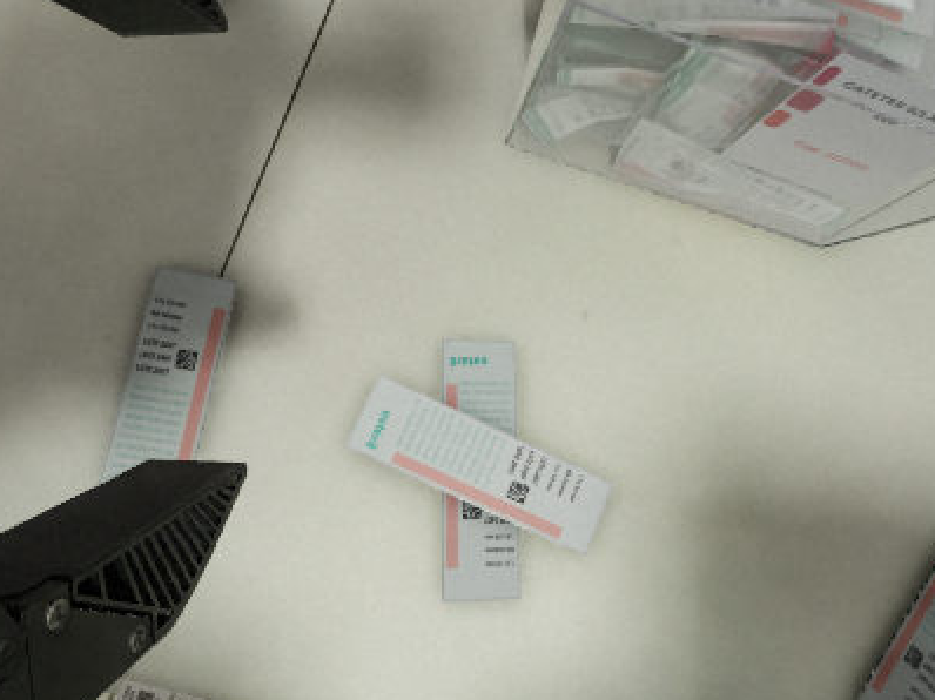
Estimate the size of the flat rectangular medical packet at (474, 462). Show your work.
Actual size ≈ 12.3 cm
Edges: (361, 409), (598, 520)
Size in pixels = √((598 − 361)² + (520 − 409)²) = 262 px
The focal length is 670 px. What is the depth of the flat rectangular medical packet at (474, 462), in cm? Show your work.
Depth = focal length × actual size ÷ size in pixels = 670 × 12.3 ÷ 262 = 31.5 cm
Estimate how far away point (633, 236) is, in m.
0.369
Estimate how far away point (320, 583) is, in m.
0.309
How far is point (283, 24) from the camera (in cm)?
35.7
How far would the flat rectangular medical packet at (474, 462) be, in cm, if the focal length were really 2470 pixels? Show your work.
Depth = focal length × actual size ÷ size in pixels = 2470 × 12.3 ÷ 262 = 116.0 cm
